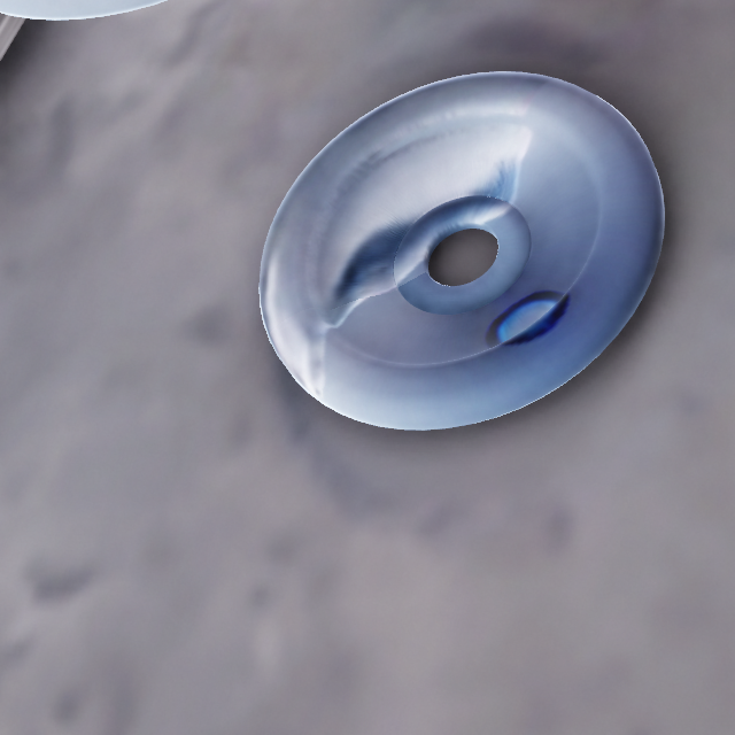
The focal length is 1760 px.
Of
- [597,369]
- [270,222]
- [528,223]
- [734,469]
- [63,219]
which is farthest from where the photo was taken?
[63,219]

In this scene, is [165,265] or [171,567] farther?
[165,265]

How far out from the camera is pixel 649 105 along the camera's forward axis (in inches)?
14.63

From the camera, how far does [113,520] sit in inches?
14.35

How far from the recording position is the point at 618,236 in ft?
1.120

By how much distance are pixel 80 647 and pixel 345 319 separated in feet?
0.277

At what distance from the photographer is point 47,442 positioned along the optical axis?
1.256 ft

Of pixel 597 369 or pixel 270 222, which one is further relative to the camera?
pixel 270 222

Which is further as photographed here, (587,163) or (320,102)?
(320,102)

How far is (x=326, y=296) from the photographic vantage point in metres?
0.366

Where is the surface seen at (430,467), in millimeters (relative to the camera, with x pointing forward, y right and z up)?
(343, 12, -20)

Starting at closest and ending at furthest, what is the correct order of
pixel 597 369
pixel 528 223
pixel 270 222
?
pixel 597 369 < pixel 528 223 < pixel 270 222

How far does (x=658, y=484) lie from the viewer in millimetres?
322

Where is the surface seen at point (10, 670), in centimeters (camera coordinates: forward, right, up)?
(35.4, -7.2, -6.1)

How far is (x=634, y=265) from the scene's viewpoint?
0.337 m

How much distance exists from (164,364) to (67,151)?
3.07 inches

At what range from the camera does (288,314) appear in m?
0.362

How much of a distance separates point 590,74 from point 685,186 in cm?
4.1

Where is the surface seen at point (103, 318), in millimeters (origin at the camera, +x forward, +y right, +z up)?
(397, -59, 11)

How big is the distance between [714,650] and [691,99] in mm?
124

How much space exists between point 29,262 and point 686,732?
0.199 meters

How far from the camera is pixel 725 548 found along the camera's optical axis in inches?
12.23
